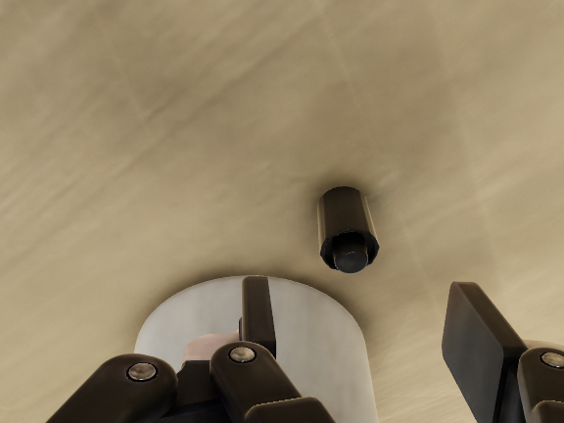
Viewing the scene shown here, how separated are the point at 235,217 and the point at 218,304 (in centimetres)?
3.0

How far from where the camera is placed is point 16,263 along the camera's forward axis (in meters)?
0.229

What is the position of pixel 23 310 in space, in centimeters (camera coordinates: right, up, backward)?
(-9.8, -3.7, -24.4)

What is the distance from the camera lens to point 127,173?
0.677ft

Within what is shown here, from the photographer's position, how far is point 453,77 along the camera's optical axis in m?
0.189

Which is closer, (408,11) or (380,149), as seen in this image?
(408,11)

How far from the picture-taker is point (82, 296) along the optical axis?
241 millimetres

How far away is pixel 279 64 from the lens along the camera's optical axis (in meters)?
0.185

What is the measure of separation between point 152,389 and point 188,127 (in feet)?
0.334

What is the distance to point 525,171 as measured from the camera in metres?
0.211

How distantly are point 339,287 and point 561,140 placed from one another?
3.53 inches

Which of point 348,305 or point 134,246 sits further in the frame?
point 348,305

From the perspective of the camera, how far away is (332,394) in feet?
0.668

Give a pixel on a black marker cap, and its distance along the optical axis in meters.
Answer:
[342, 217], 0.199 meters

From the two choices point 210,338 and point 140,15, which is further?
point 140,15

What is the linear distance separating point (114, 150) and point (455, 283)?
0.353 feet

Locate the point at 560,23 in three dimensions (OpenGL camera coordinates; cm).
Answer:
(7.5, 5.1, -18.0)

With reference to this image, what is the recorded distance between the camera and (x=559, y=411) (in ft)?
0.339
